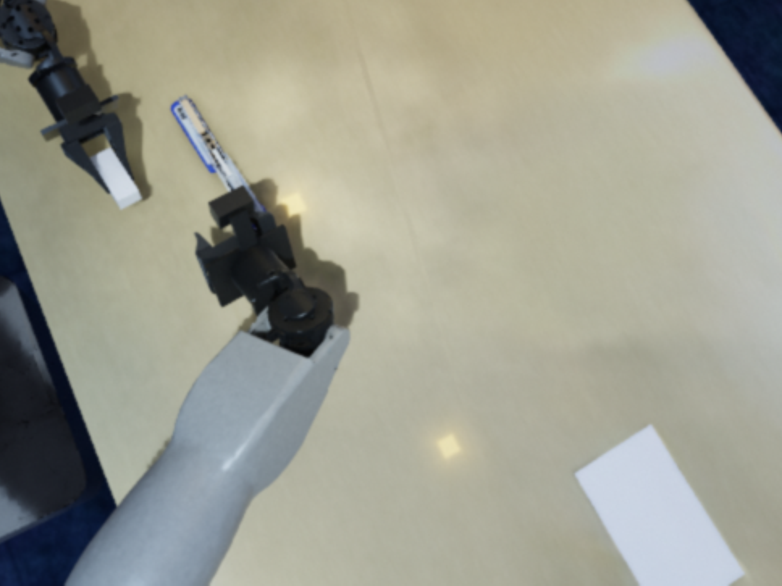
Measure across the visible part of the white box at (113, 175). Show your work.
Actual size ≈ 7.8 cm
Edge pixels: (99, 153), (131, 203)
Size in the image = √((131 − 99)² + (203 − 153)²) = 59 px
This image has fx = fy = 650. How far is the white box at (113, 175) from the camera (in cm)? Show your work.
Depth = focal length × actual size / size in the image = 650 × 7.8 / 59 = 85.9 cm
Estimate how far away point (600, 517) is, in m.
0.865
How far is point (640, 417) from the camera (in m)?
0.919
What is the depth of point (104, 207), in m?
0.900
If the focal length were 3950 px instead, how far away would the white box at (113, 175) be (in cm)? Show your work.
Depth = focal length × actual size / size in the image = 3950 × 7.8 / 59 = 522.2 cm
